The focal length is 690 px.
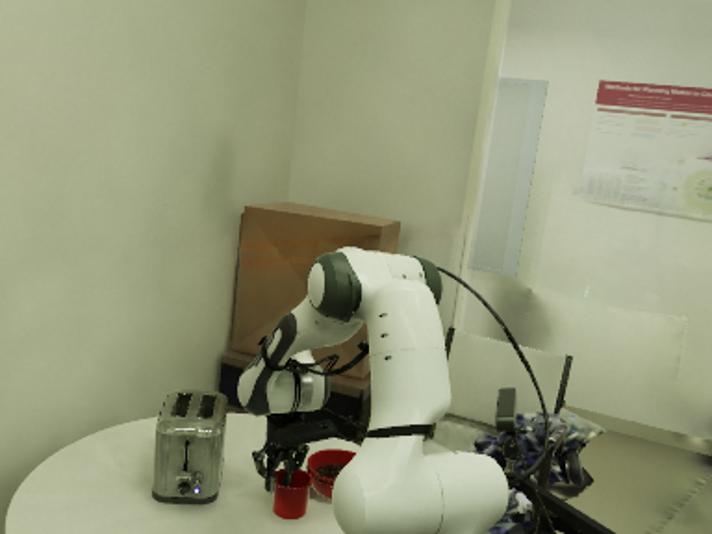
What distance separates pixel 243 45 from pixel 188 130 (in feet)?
1.308

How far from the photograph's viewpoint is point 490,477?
940 mm

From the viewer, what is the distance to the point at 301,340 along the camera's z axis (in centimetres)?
122.6

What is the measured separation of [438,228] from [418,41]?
2.222ft

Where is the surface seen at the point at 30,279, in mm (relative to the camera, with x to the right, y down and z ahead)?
(-776, 29, 1628)

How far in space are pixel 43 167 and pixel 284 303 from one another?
1019 mm

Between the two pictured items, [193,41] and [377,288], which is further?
[193,41]

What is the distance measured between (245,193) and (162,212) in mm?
465

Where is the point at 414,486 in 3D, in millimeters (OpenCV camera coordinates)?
(75, 283, 885)

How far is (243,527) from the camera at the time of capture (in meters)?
1.489

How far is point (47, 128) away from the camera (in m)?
1.594

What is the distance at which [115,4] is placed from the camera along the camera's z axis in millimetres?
1722

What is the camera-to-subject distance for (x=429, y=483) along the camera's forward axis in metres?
0.896

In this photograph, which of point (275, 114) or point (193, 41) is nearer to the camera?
point (193, 41)

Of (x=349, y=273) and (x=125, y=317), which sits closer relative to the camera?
(x=349, y=273)

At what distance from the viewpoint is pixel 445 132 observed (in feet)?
8.134

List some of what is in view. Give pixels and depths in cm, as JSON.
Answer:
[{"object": "red bowl", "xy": [330, 458], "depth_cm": 173.7}, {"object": "silver toaster", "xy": [193, 427], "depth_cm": 151.1}]

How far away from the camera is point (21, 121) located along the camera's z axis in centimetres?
152.4
